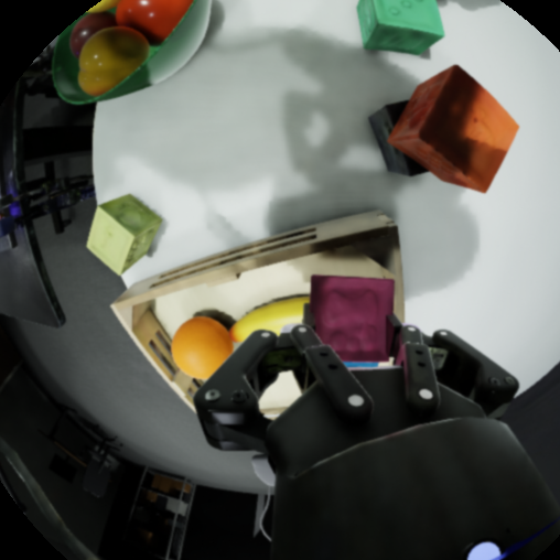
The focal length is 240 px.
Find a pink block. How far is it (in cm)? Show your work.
Position in the image: (352, 325)
Edge pixels: (348, 361), (353, 276)
Apparent size = √((353 - 348)² + (361 - 276)²) = 85 px
Actual size ≈ 5.3 cm
Distance from the camera = focal length × actual size / apparent size = 240 × 5.3 / 85 = 15.0 cm
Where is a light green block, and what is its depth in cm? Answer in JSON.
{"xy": [116, 222], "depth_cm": 16.7}
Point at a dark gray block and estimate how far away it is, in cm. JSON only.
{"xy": [394, 160], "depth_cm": 17.0}
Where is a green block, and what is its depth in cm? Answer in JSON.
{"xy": [381, 31], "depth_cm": 9.8}
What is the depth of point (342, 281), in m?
0.149
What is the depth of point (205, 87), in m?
0.153
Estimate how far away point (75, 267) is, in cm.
107.8
